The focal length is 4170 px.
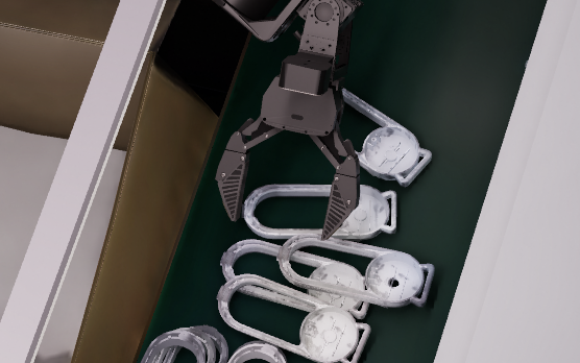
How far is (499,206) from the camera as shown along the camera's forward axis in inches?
158.04

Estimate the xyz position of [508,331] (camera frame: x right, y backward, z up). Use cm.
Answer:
(20.6, -393.2, -14.1)

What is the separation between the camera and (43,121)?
4835mm

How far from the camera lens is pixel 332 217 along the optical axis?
14.670 feet

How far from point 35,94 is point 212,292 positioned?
1.253 feet

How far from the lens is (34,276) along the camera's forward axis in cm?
335.6

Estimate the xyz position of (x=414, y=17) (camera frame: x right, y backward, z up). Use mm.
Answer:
(141, -4728, 186)

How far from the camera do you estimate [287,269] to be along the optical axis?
4.541 meters

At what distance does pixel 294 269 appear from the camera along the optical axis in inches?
179.77

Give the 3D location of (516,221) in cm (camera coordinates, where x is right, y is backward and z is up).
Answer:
(21.7, -399.1, -3.8)

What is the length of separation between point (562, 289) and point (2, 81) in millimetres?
1038

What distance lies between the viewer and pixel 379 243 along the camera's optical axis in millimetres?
4581

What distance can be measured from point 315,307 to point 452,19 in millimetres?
408

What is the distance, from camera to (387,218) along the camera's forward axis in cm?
457.8

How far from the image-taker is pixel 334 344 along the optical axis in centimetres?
450.8

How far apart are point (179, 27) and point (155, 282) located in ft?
2.574

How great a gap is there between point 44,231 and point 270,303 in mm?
1186
